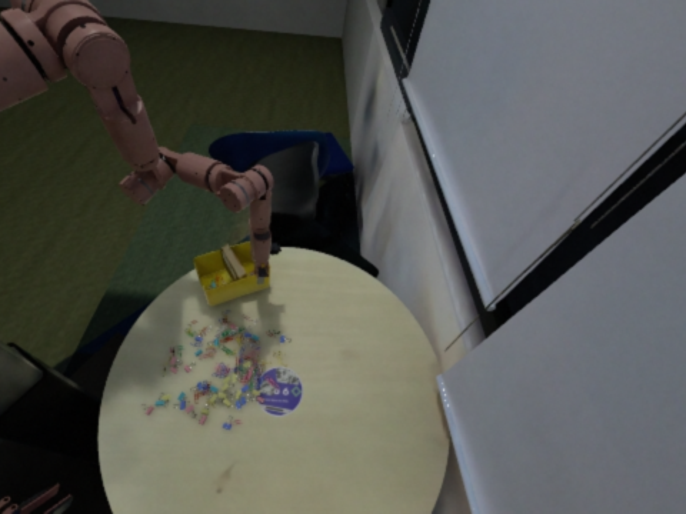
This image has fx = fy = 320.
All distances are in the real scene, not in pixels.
Next, the distance between point (276, 204) and point (273, 386). -> approx. 83.2 centimeters
Next, the distance between point (56, 27) and point (125, 80). -> approx. 9.5 centimeters
Next, the distance between point (270, 133) and point (93, 479). -> approx. 138.5 centimeters
